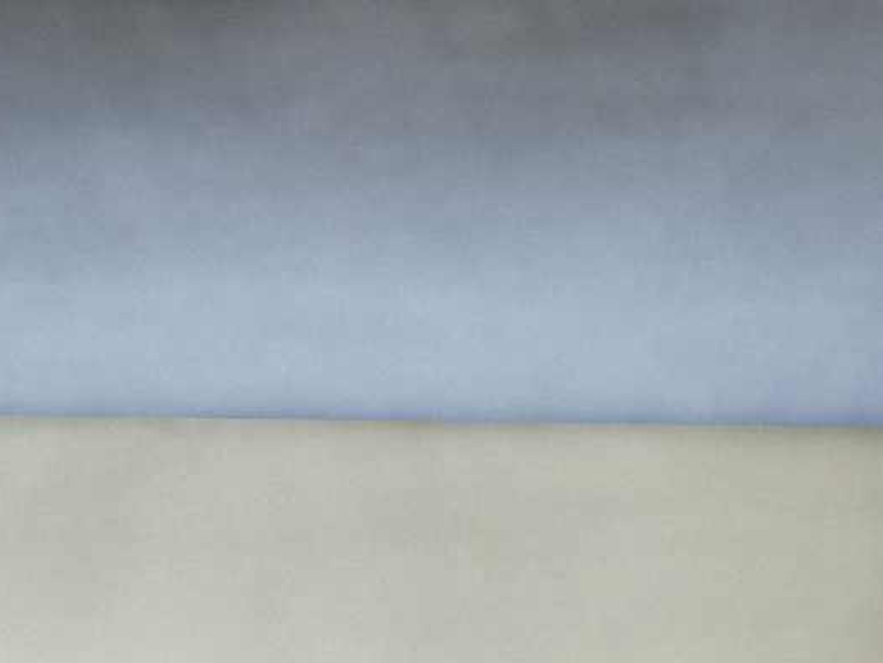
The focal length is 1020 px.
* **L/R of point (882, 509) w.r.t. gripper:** right
